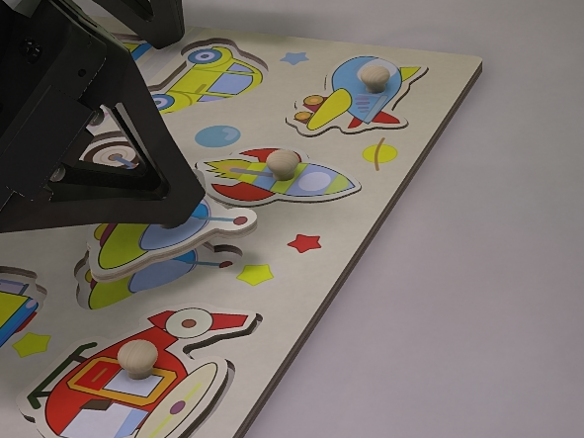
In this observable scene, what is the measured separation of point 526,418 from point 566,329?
0.154 feet

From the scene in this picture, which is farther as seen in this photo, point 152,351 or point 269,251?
point 269,251

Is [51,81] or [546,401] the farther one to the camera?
[546,401]

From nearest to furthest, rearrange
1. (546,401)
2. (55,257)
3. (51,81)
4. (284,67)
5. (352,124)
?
1. (51,81)
2. (546,401)
3. (55,257)
4. (352,124)
5. (284,67)

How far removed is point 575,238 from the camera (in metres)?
0.492

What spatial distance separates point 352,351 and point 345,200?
0.085m

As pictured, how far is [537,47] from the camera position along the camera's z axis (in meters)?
0.626

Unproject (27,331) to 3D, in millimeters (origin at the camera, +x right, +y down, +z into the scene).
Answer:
(-90, 38, 459)

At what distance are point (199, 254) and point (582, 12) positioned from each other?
0.261 m

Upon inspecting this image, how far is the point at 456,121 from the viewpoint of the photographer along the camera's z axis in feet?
1.880

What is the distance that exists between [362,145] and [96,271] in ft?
0.469

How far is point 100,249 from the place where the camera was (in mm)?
463

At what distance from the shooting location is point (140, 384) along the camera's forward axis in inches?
16.94

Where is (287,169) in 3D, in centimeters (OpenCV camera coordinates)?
(-0.2, -1.9, 52.4)

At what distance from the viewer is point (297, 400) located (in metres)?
0.428

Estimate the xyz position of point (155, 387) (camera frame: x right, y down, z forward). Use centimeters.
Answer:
(-4.3, 5.3, 42.8)

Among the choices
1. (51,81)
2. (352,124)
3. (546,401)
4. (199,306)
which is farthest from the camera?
(352,124)

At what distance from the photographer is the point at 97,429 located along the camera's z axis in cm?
41.3

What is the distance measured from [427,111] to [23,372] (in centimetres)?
21.6

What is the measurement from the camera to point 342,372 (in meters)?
0.438

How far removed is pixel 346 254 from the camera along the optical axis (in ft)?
1.589

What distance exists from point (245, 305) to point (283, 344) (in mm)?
27

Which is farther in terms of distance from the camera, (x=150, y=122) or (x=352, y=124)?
(x=352, y=124)
